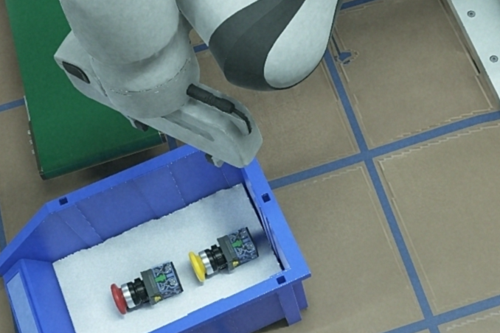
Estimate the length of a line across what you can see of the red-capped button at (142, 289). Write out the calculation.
Real size ≈ 7.8 cm
Edges: (114, 300), (178, 276)
Apparent size = √((178 − 114)² + (300 − 276)²) = 68 px
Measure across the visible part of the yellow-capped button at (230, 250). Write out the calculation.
Real size ≈ 7.9 cm
Edges: (193, 268), (254, 240)
Apparent size = √((254 − 193)² + (268 − 240)²) = 67 px
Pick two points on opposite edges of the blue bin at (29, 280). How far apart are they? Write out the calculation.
Real size ≈ 34.3 cm
Edges: (18, 329), (284, 218)
Apparent size = √((284 − 18)² + (329 − 218)²) = 288 px
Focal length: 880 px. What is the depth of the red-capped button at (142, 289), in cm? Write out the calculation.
Depth = focal length × real size / apparent size = 880 × 7.8 / 68 = 100.9 cm
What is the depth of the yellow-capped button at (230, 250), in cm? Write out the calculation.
Depth = focal length × real size / apparent size = 880 × 7.9 / 67 = 103.8 cm
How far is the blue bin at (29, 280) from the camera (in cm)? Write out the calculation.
Depth = focal length × real size / apparent size = 880 × 34.3 / 288 = 104.8 cm
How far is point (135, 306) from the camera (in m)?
1.044
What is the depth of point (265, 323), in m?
1.052
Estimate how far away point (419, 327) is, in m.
1.058
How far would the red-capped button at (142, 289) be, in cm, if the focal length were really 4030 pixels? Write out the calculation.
Depth = focal length × real size / apparent size = 4030 × 7.8 / 68 = 462.3 cm
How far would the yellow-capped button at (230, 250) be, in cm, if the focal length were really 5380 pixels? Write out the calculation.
Depth = focal length × real size / apparent size = 5380 × 7.9 / 67 = 634.4 cm
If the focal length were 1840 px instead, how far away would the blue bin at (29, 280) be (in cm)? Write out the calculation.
Depth = focal length × real size / apparent size = 1840 × 34.3 / 288 = 219.1 cm
